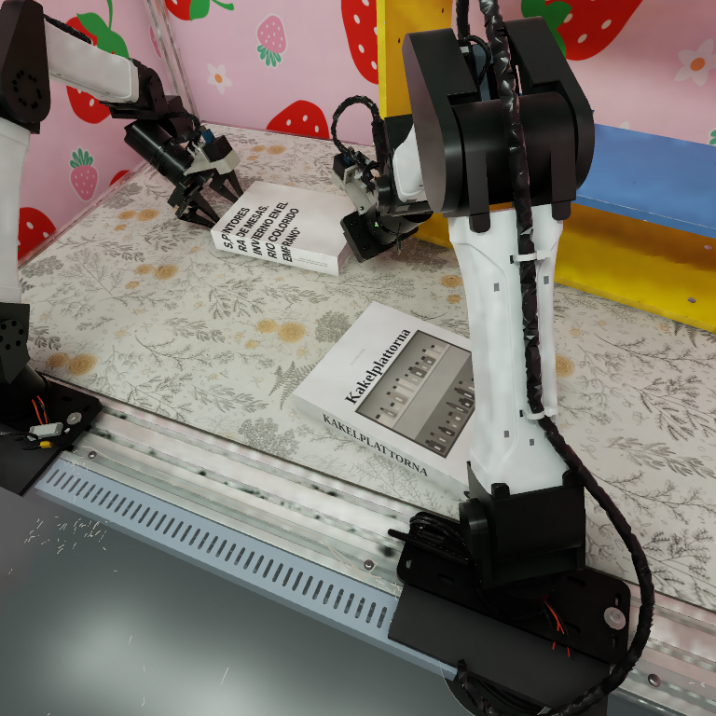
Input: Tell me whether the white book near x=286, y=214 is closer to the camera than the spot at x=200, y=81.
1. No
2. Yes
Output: 2
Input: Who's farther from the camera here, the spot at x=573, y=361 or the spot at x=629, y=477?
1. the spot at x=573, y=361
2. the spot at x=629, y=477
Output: 1
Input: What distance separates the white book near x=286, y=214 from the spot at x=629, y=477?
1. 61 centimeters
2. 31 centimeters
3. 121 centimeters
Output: 1
